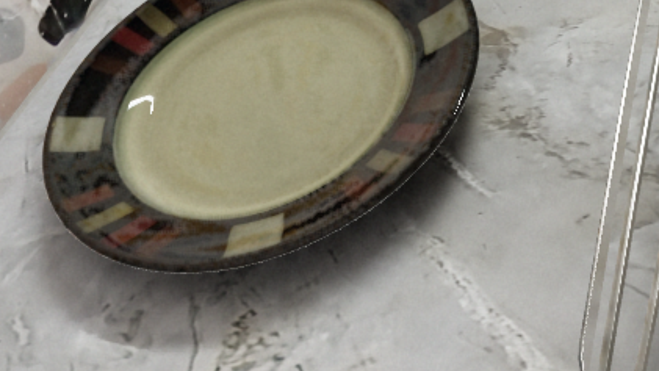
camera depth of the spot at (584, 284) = 33.1 centimeters
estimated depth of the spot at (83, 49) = 54.7 centimeters
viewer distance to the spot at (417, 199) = 38.4 centimeters
